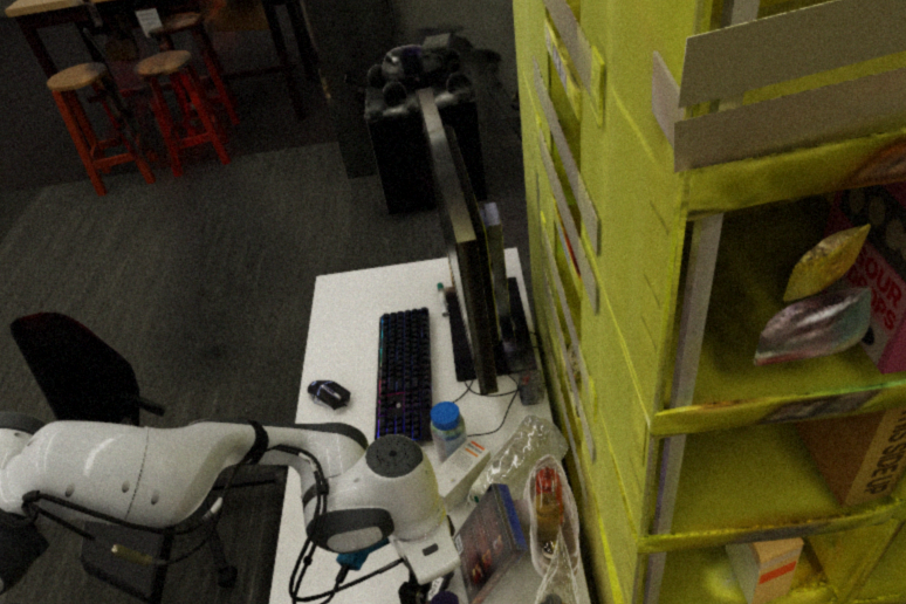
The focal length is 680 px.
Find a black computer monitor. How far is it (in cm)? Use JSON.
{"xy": [481, 329], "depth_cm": 129.4}
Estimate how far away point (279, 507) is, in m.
2.33
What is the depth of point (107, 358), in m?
2.03
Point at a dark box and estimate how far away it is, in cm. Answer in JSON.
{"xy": [495, 547], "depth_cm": 116.5}
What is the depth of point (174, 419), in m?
2.69
